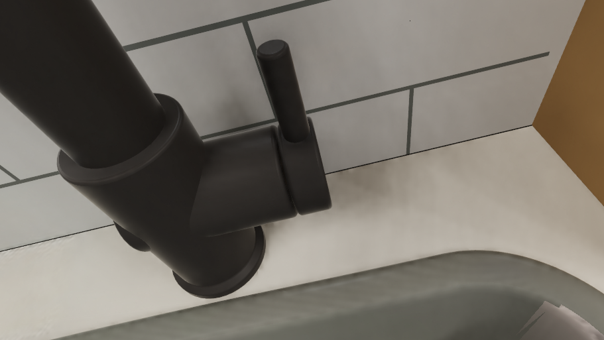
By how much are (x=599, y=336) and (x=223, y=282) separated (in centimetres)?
11.3

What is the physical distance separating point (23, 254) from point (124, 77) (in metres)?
0.134

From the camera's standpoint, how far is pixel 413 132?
0.451 feet

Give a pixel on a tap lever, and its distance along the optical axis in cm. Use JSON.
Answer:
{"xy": [276, 68], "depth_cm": 7.4}

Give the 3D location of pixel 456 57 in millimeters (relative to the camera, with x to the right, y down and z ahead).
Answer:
(53, -38, 114)

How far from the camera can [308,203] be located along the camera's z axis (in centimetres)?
9.4

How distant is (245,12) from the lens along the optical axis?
0.094 m

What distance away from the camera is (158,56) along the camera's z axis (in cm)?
10.0

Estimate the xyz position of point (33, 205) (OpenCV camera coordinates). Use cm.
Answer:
(-10.7, 1.4, 14.0)

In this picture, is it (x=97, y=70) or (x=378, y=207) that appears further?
(x=378, y=207)

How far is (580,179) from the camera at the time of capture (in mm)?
123

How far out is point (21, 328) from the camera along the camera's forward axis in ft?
0.430

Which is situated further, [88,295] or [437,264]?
[88,295]

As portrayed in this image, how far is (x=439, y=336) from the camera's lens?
0.135 metres

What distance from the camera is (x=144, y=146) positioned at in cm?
7.9

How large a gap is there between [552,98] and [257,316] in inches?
5.34

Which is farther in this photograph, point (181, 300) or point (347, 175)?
point (347, 175)

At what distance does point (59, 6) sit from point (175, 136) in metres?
0.032
